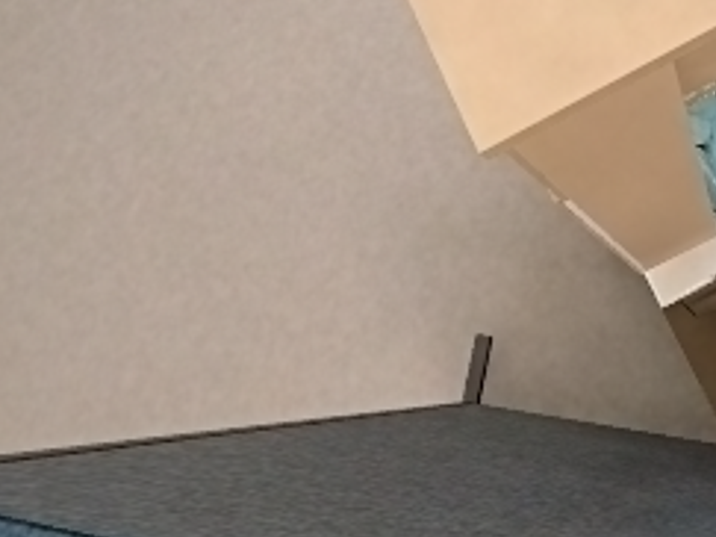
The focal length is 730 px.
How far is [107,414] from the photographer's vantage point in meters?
1.756

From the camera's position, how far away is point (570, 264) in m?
1.338

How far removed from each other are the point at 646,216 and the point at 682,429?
0.891m

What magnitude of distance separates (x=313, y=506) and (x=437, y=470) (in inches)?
7.40

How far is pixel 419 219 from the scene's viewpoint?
1.502 meters

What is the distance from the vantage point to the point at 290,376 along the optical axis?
1582 millimetres

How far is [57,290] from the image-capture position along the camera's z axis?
6.129 feet

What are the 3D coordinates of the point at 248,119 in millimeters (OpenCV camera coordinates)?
(-198, -323, 1729)

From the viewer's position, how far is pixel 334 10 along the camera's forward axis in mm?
1678

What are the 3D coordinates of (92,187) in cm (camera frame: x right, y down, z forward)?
(-49.6, -19.1, 187.9)

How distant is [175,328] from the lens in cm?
172.0

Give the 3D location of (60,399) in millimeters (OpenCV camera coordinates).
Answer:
(-502, 231, 1813)

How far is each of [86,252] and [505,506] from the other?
1405 millimetres

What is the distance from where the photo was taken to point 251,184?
5.567 feet

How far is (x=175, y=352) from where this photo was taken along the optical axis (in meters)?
1.710
